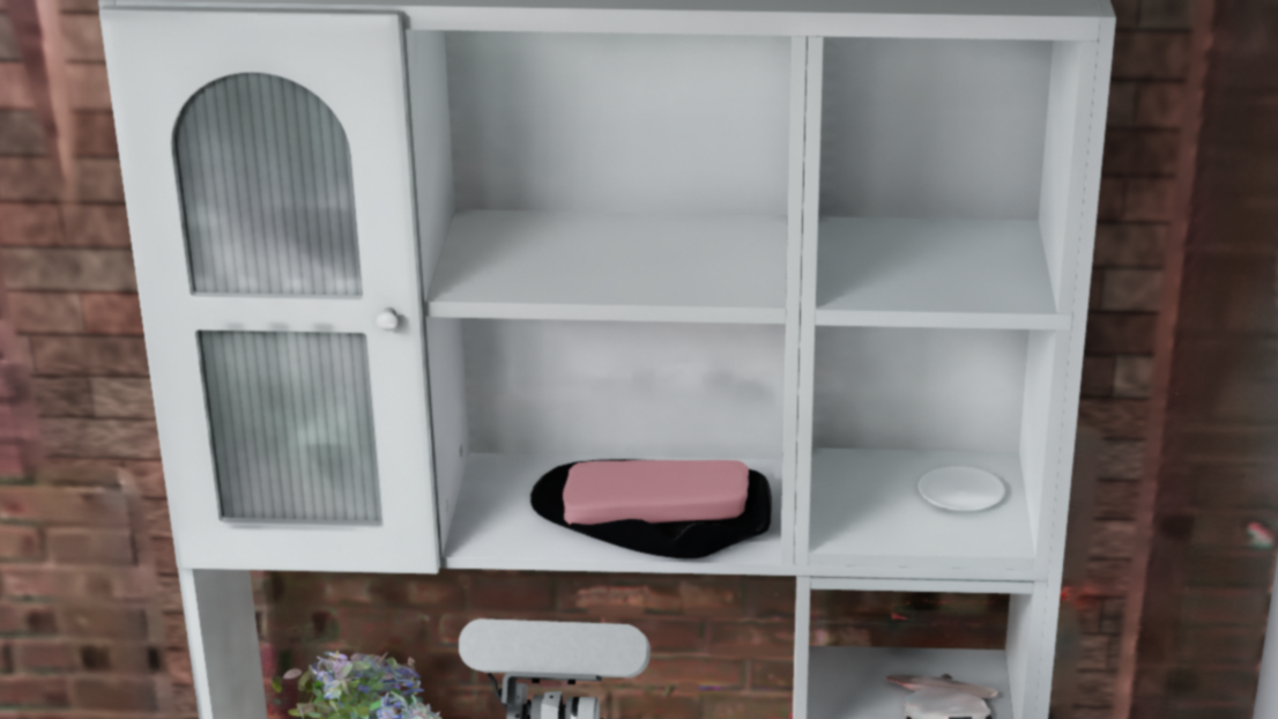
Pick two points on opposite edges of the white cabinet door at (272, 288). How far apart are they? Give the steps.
True size ≈ 30.0 cm
Edges: (139, 298), (419, 279)
Size in the image = √((419 − 139)² + (298 − 279)²) = 281 px
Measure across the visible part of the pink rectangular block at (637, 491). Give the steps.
True size ≈ 21.4 cm
Edges: (562, 493), (747, 489)
Size in the image = √((747 − 562)² + (493 − 489)²) = 185 px
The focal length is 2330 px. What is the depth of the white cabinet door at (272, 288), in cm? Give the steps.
Depth = focal length × true size / size in the image = 2330 × 30.0 / 281 = 248.8 cm
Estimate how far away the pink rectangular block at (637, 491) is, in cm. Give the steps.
Depth = focal length × true size / size in the image = 2330 × 21.4 / 185 = 269.5 cm
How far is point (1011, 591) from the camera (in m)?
2.65
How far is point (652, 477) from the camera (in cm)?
272.1
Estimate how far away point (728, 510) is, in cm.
269.6
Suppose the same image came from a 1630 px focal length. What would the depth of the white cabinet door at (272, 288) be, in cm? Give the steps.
Depth = focal length × true size / size in the image = 1630 × 30.0 / 281 = 174.0 cm
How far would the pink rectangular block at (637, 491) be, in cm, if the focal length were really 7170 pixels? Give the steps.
Depth = focal length × true size / size in the image = 7170 × 21.4 / 185 = 829.4 cm
